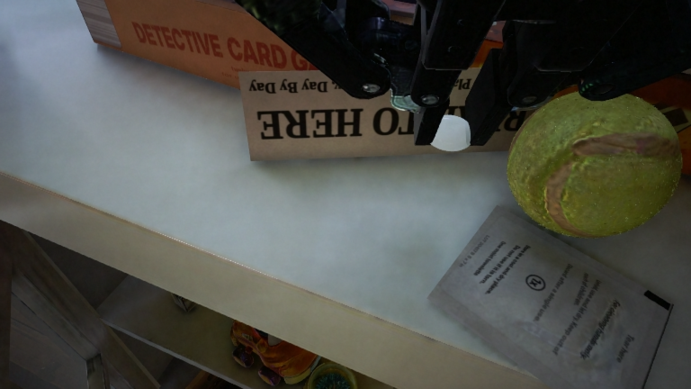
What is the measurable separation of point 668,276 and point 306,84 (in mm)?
183

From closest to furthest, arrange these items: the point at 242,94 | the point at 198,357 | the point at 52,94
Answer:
the point at 242,94, the point at 52,94, the point at 198,357

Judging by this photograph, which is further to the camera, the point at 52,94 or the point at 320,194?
the point at 52,94

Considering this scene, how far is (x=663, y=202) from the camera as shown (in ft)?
0.477

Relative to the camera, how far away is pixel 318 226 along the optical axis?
180mm

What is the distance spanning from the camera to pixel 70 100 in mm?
244

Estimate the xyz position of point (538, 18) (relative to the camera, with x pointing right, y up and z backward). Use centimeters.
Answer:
(4.4, 4.0, -8.9)

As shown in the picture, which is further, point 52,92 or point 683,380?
point 52,92

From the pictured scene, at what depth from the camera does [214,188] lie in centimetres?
19.4

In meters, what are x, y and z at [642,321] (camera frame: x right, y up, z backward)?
(0.115, -0.049, -0.150)

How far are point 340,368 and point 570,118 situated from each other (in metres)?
0.426

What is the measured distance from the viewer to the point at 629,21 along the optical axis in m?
0.112

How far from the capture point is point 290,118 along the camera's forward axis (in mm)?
197

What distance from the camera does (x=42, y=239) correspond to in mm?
448

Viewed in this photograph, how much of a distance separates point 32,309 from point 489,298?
1.450ft

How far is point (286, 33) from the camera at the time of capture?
9.3cm

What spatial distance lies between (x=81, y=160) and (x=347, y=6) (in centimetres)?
17.1
